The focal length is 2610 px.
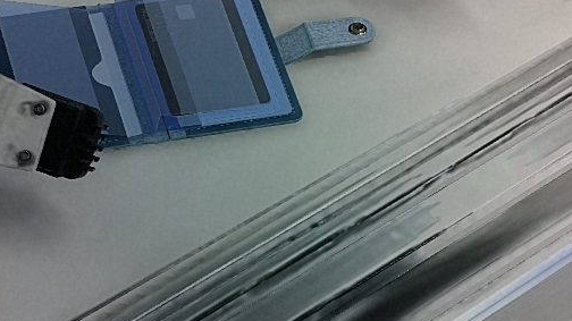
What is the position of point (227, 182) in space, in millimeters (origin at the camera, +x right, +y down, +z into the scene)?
(-30, 11, 1325)

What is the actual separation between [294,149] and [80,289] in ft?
0.48

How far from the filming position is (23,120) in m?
1.23

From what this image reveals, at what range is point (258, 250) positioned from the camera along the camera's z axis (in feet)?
4.30

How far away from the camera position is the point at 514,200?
132.5 cm

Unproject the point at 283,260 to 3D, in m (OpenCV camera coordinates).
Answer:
(-0.001, 0.049, 1.274)

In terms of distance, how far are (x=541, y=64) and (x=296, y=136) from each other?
0.496ft

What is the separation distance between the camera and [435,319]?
1255 mm

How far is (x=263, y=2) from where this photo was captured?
4.652ft

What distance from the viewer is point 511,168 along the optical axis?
1.33 metres

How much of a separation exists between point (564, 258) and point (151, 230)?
0.674 feet

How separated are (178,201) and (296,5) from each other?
161 mm

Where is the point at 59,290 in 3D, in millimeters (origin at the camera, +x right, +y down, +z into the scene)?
(-110, 63, 1267)

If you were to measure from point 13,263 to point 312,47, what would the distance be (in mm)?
213

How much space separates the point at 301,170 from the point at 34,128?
0.547 ft

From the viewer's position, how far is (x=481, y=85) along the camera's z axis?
138.6 centimetres

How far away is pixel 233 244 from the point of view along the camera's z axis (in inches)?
51.60

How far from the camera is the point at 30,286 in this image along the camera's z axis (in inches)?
49.91
